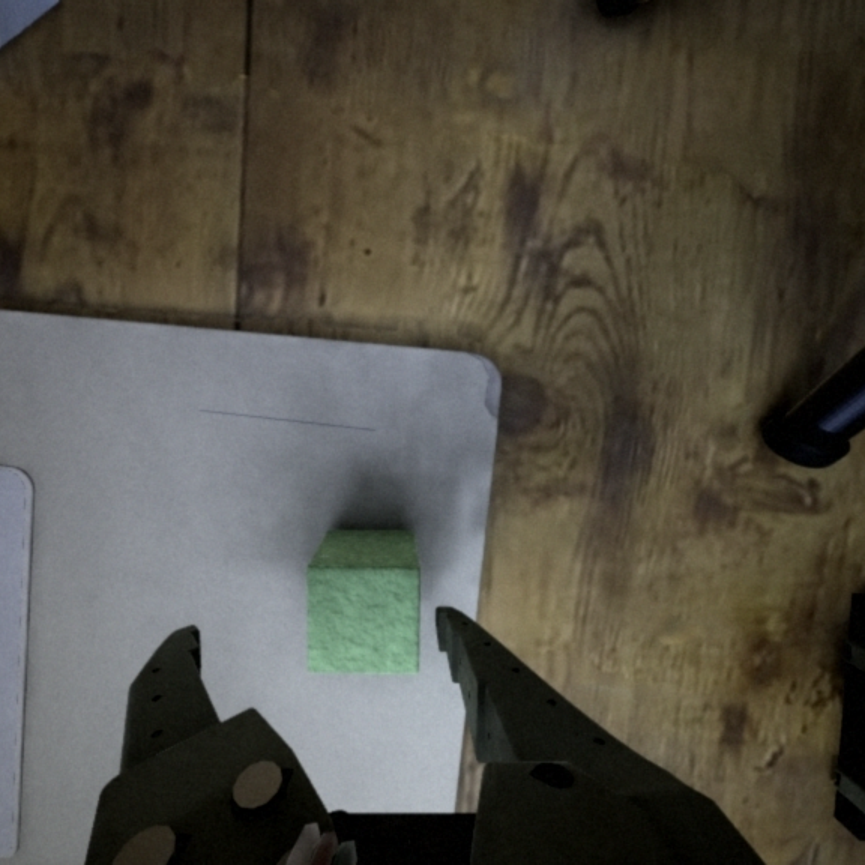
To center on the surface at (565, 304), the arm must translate right.
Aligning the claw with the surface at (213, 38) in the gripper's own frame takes 67 mm left and 207 mm up.
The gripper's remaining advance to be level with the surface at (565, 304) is 40 mm.
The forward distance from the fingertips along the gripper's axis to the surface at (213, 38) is 43 mm.
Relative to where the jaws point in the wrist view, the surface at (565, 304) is 105 mm up.
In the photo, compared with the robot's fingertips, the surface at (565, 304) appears higher.
